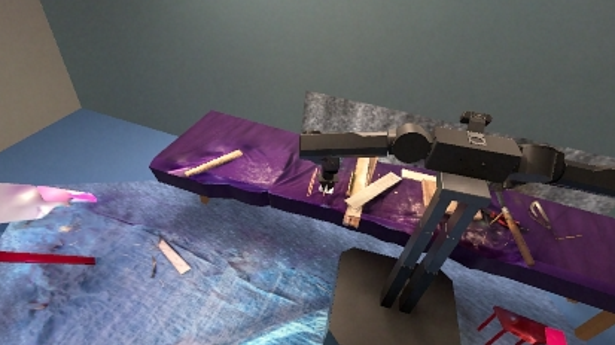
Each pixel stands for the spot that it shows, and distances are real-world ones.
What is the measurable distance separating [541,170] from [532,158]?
0.152 ft

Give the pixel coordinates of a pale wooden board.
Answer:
[356,202]

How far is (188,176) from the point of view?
1754 millimetres

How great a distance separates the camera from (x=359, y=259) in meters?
1.881

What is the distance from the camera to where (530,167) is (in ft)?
3.873

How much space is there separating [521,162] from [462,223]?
0.271 metres

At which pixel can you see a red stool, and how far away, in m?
[518,321], 1.730 m

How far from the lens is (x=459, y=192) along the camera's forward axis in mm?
1167

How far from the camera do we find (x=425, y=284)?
4.901 feet

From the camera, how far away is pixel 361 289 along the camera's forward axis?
1.727 m

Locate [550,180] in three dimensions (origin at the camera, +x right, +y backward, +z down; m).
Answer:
(0.800, -1.206, 0.033)

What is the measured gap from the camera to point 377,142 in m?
1.247

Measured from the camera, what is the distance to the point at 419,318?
1.641m

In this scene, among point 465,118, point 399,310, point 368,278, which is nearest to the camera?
point 465,118

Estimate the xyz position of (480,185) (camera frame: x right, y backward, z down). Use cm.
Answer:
(58.6, -121.0, 4.8)

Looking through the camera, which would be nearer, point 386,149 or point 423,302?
point 386,149

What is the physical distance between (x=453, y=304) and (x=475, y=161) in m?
0.913

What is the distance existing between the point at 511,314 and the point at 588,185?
0.887 meters

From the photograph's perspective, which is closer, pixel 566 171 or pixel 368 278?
pixel 566 171
